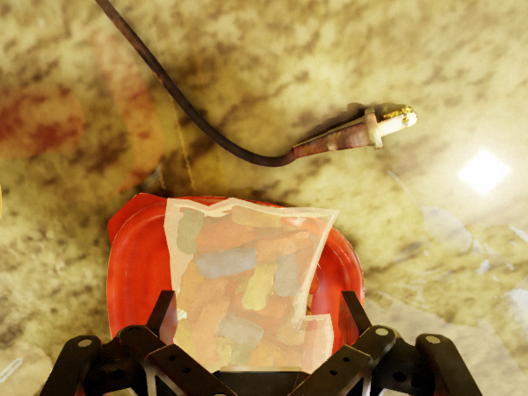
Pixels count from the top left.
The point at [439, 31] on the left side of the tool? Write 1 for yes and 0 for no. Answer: 0
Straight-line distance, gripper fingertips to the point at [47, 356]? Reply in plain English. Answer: The straight-line distance between the gripper tips and the point at [47, 356] is 181 millimetres.
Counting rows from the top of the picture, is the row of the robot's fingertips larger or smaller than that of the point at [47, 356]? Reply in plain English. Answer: The row number is smaller for the robot's fingertips.
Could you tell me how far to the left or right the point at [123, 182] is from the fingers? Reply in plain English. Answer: To be in line with the point at [123, 182], the fingertips should slide 79 millimetres left.
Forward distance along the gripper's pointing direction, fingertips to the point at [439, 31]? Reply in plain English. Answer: The point at [439, 31] lies ahead of the gripper tips, along the gripper axis, by 10 millimetres.
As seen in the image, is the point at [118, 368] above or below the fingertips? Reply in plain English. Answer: In the image, the point at [118, 368] is below the fingertips.
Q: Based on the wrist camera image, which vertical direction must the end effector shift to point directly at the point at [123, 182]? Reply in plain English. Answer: For the fingers to point right at the point at [123, 182], the wrist-cam view says move up.
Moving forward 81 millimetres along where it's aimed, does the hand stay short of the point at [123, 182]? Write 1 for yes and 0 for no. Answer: 0
